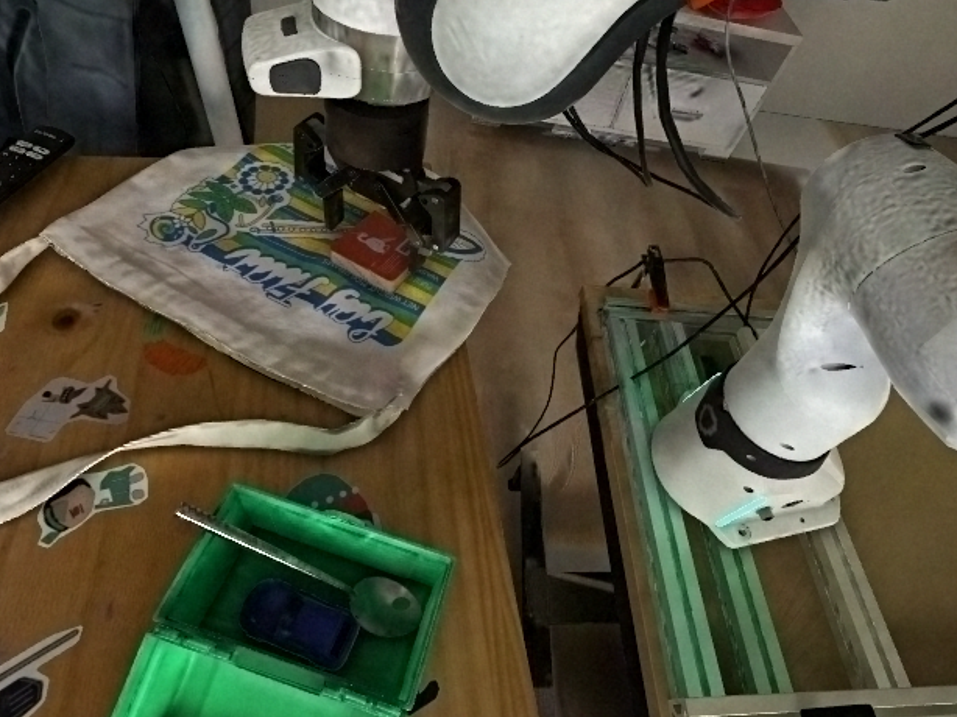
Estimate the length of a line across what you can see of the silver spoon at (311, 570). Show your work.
Physical size ≈ 16.2 cm
Edge pixels: (179, 505), (419, 624)
Size in pixels = √((419 − 179)² + (624 − 505)²) = 268 px
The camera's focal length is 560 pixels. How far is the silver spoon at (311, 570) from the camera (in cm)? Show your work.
Distance = focal length × physical size / size in pixels = 560 × 16.2 / 268 = 33.9 cm
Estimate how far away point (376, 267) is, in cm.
49.8
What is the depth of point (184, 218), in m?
0.518
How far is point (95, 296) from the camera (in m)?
0.459
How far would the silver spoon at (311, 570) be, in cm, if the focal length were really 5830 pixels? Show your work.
Distance = focal length × physical size / size in pixels = 5830 × 16.2 / 268 = 352.4 cm
